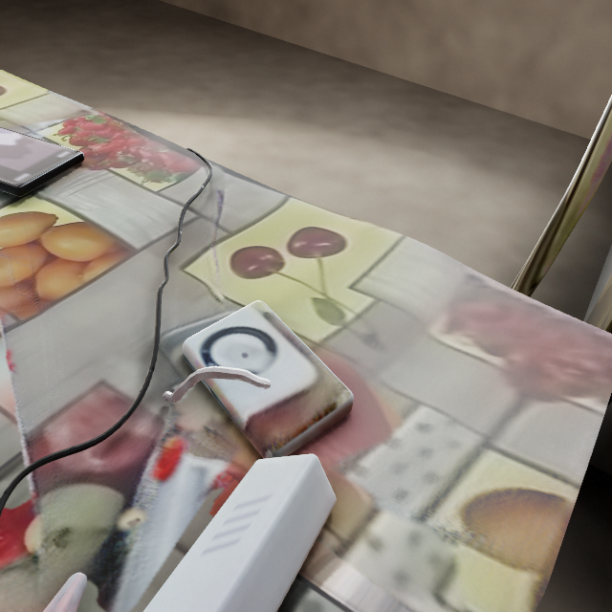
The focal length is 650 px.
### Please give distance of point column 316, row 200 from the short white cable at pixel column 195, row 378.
About 166.8 centimetres.

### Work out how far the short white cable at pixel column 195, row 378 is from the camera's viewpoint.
32.5 centimetres or so.

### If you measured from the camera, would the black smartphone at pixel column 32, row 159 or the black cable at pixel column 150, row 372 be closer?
The black cable is nearer.

